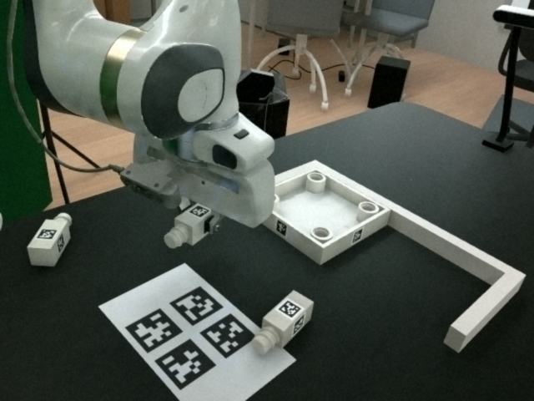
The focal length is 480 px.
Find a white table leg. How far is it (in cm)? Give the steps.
Position in the image: (41, 246)
Edge pixels: (37, 232), (64, 248)
Apparent size = √((64 − 37)² + (248 − 232)²) = 31 px
Physical size ≈ 4.1 cm
Depth = focal length × physical size ÷ apparent size = 480 × 4.1 ÷ 31 = 63.5 cm
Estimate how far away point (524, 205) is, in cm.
86.6
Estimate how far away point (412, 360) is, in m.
0.553
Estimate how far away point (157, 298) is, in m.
0.599
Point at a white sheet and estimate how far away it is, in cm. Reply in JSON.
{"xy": [188, 334], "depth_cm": 55.6}
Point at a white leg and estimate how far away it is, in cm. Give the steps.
Position in the image: (186, 228)
Edge pixels: (179, 214), (198, 240)
Apparent size = √((198 − 179)² + (240 − 214)²) = 32 px
Physical size ≈ 4.1 cm
Depth = focal length × physical size ÷ apparent size = 480 × 4.1 ÷ 32 = 61.5 cm
